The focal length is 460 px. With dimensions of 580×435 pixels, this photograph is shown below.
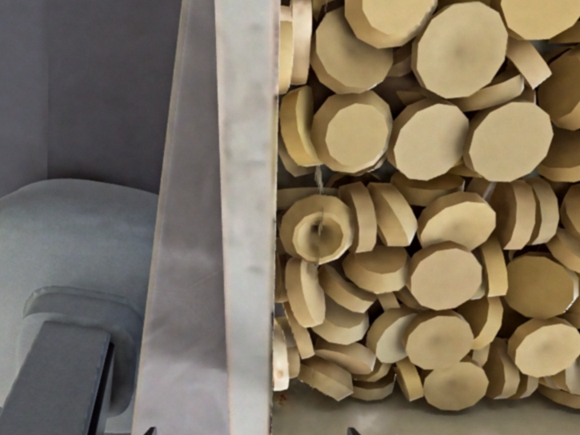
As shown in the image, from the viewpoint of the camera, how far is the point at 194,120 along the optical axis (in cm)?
25.9

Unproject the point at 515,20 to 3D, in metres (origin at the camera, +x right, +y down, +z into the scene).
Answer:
(0.092, -0.081, 0.204)

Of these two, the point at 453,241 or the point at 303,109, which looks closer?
the point at 303,109

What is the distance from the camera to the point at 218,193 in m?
0.276

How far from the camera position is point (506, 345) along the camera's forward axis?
28.8 cm

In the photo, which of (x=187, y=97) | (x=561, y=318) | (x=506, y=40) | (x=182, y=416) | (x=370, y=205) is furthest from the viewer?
(x=182, y=416)

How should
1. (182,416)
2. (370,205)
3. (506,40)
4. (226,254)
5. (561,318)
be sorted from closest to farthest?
(226,254)
(506,40)
(370,205)
(561,318)
(182,416)

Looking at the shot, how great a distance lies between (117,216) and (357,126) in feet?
2.327

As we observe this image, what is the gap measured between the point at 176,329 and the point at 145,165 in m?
0.783

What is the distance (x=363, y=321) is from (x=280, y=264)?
59mm

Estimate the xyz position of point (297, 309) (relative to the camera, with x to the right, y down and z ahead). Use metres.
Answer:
(0.003, 0.046, 0.228)

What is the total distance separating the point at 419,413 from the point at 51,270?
2.432 ft

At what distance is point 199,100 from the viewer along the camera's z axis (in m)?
0.255

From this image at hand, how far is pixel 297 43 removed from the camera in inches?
8.16

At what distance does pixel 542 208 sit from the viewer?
9.92 inches

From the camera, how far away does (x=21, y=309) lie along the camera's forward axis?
0.833m

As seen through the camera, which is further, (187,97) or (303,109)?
(187,97)

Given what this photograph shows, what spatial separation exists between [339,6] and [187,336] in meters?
0.223

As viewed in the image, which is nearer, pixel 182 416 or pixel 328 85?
pixel 328 85

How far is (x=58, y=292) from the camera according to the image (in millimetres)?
817

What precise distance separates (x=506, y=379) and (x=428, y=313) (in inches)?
2.67

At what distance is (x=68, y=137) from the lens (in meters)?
0.983

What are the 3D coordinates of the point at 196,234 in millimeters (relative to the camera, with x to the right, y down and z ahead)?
(-59, 11, 284)
